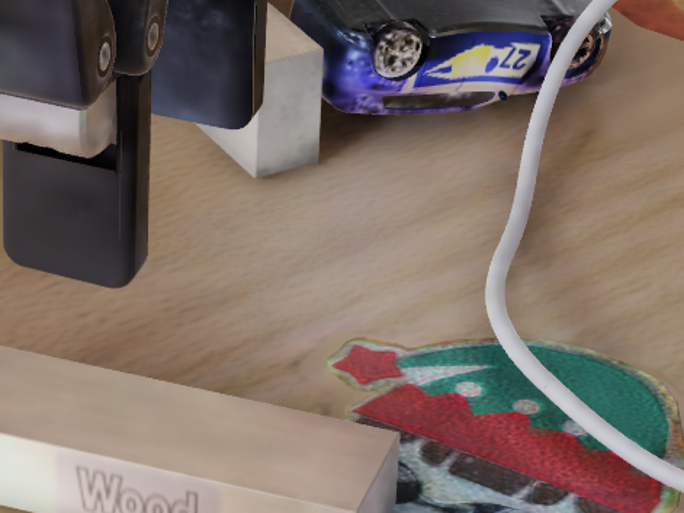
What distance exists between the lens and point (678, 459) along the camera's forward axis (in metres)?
0.608

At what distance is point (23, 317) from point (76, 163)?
0.117m

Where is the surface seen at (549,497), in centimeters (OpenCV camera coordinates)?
(3.5, 4.1, 59.6)

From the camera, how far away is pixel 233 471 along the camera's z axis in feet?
1.878

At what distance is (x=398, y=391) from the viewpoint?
0.622 m

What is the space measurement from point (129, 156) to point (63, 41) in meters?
0.045

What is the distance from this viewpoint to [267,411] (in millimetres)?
588

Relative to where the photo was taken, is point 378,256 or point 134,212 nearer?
point 134,212

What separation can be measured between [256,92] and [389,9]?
0.119 meters

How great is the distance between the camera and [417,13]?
69.2cm

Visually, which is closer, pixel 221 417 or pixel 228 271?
pixel 221 417

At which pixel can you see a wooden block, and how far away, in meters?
(99, 430), 0.581 meters

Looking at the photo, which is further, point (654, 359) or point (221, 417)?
point (654, 359)

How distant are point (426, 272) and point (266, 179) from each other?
4.4 centimetres

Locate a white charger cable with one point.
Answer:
[639,461]

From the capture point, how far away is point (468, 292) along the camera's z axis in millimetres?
651

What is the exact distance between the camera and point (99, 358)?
2.055ft

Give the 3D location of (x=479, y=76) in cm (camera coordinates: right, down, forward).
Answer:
(2.8, -3.6, 70.0)

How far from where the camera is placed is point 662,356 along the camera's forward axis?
63.5cm
